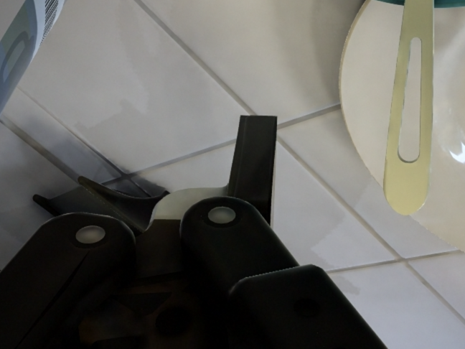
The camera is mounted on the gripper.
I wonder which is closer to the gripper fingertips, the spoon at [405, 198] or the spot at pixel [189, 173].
spoon at [405, 198]
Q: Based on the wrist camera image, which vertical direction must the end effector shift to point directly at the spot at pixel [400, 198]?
down
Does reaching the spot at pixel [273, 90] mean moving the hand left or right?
left
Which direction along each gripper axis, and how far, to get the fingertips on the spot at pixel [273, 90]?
left: 3.1 cm / down: 5.9 cm / forward: 18.6 cm
